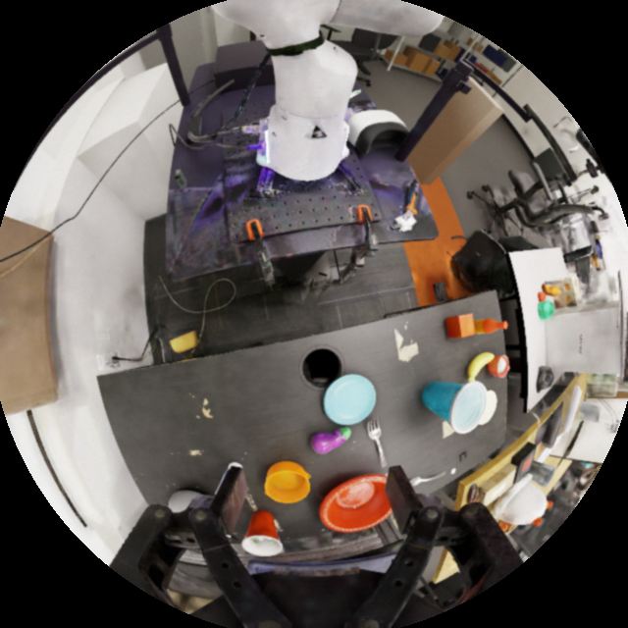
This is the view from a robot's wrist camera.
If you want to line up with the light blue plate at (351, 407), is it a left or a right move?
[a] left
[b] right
b
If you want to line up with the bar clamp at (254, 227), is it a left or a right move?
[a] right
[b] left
b
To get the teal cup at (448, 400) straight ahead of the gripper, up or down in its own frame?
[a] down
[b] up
a
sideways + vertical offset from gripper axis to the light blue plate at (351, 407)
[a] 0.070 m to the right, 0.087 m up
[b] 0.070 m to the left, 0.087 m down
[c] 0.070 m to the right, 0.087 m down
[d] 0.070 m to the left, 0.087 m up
c
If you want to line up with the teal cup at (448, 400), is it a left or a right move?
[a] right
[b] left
a
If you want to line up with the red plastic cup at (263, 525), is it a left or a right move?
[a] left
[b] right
a
